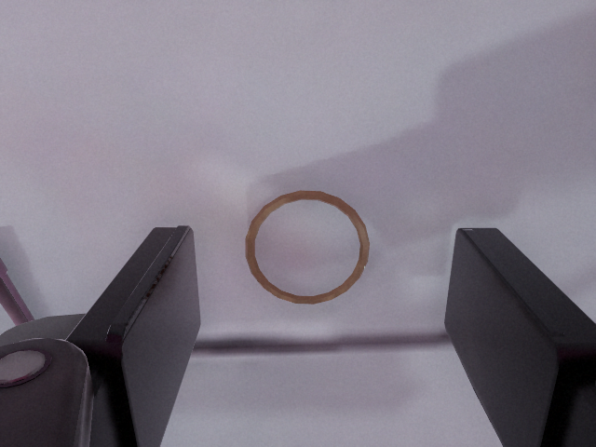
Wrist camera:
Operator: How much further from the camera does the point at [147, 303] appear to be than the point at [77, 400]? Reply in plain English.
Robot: The point at [147, 303] is farther by 20 mm.
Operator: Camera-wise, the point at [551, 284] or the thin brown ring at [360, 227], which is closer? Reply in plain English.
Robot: Looks like the point at [551, 284].
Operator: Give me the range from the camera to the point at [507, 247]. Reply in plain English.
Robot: Around 78 mm.
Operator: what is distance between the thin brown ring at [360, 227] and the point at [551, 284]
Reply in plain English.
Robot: It comes to 39 mm.
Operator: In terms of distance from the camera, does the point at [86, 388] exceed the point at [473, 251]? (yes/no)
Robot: No.
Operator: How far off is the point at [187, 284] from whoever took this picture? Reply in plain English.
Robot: The depth is 83 mm.
